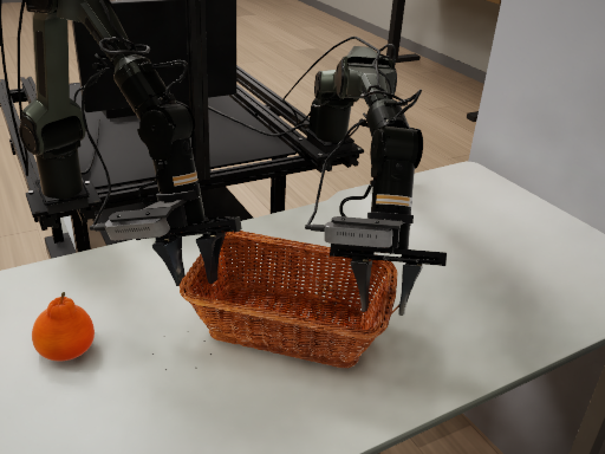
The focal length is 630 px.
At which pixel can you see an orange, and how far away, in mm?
[62,328], 868 mm

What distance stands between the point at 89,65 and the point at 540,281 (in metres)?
0.941

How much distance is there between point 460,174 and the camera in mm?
1486

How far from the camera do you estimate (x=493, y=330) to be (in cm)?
100.1

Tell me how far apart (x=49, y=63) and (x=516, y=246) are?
89.6 cm

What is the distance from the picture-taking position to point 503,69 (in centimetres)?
141.7

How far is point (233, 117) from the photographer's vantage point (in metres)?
1.673

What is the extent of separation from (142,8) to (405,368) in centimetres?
83.8

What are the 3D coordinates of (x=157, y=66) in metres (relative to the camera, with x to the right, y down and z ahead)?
(-0.201, -0.223, 0.877)

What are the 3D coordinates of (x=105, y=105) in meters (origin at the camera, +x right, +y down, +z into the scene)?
(-0.400, -0.246, 1.282)

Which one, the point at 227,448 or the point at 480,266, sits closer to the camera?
the point at 227,448

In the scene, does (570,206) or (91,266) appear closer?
(91,266)

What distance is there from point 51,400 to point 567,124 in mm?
1091

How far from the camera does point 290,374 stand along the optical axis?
89.5 centimetres

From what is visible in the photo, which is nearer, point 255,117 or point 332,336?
point 332,336

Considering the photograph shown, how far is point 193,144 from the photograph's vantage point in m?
1.333

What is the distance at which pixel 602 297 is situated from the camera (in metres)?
1.092

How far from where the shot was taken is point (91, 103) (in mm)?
1266
